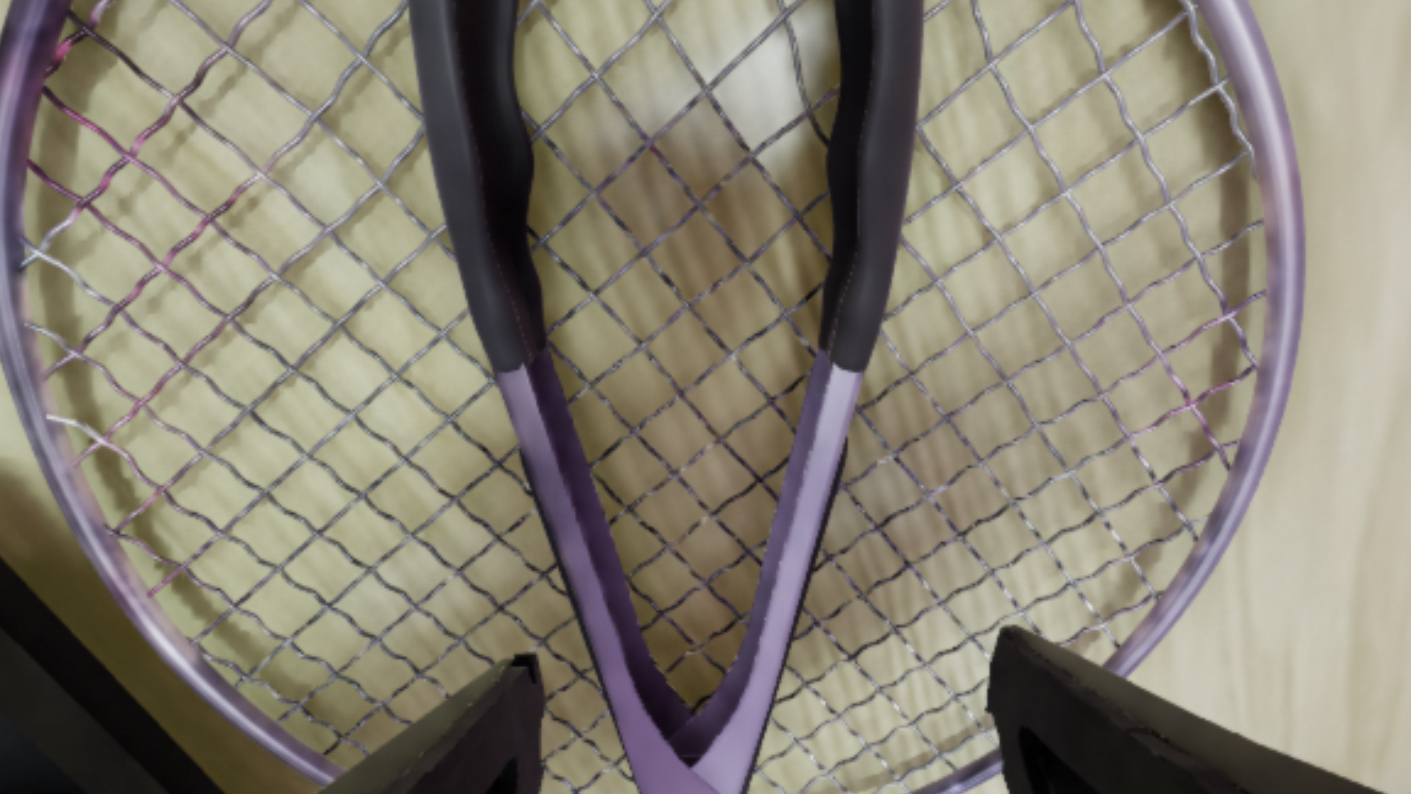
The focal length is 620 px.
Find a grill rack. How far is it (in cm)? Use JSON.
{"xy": [23, 89], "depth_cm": 10.3}
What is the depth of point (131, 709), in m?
0.149
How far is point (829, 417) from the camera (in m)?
0.112
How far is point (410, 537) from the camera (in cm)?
14.6
